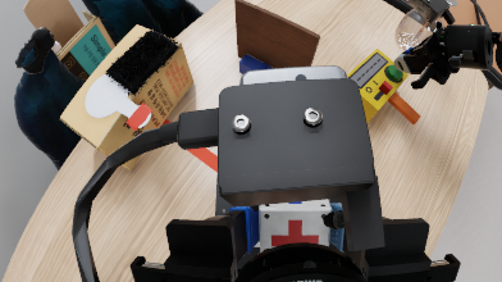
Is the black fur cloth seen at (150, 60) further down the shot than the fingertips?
no
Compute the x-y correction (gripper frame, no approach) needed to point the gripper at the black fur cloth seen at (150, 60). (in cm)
left: 17.2 centimeters, up: 14.2 centimeters
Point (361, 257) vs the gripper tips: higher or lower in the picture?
lower
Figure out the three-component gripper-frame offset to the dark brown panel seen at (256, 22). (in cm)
left: 4.5 centimeters, up: 19.3 centimeters, forward: 17.2 centimeters
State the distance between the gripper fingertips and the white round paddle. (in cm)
26.7 centimeters
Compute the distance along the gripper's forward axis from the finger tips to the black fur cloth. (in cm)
12.3 centimeters
